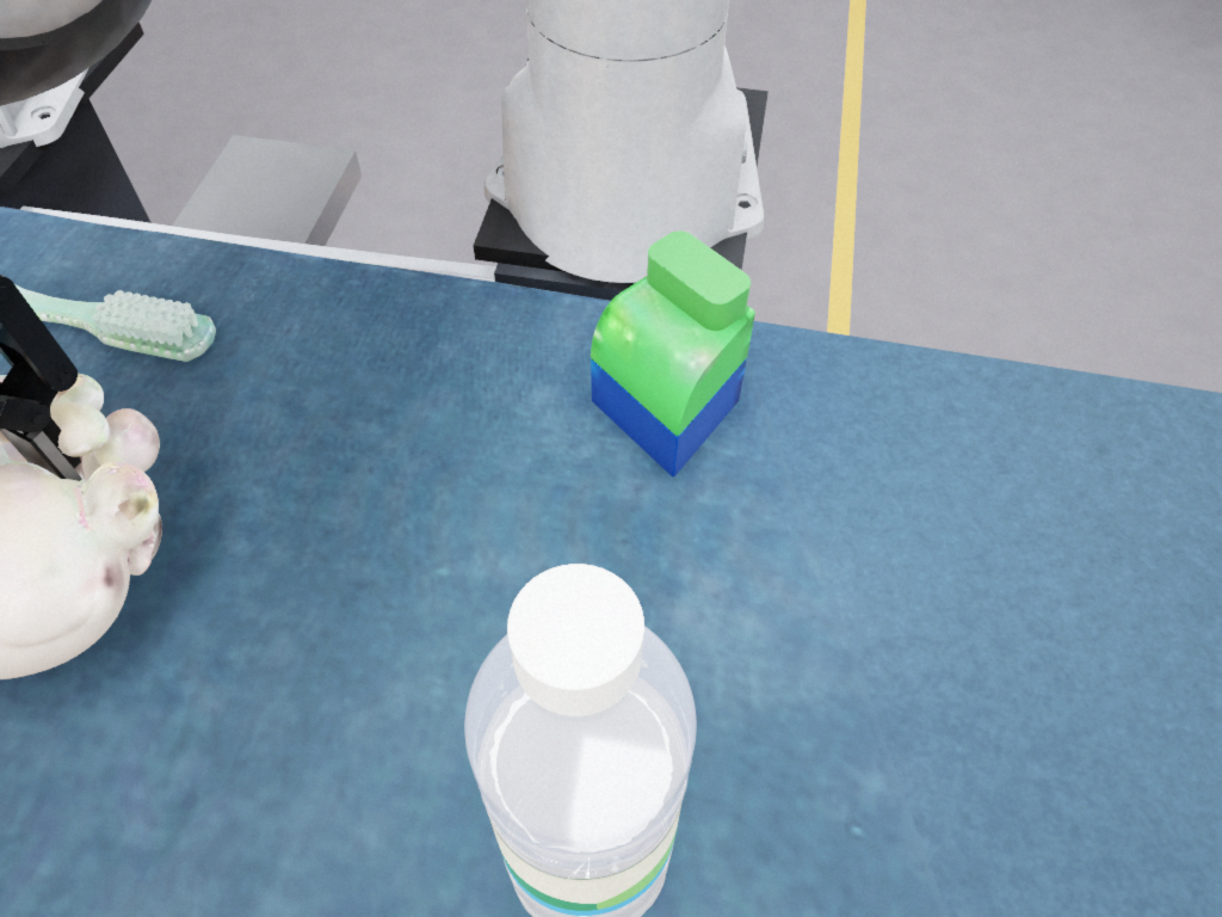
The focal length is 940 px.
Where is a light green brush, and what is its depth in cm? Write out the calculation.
Pixel: (178, 340)
Edges: (107, 344), (118, 291)
Apparent size = √((118 - 107)² + (344 - 291)²) = 54 px
Actual size ≈ 3.3 cm
Depth = focal length · actual size / apparent size = 940 · 3.3 / 54 = 57.4 cm
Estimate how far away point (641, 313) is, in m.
0.48
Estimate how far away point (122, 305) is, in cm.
55.1
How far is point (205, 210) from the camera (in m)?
0.68
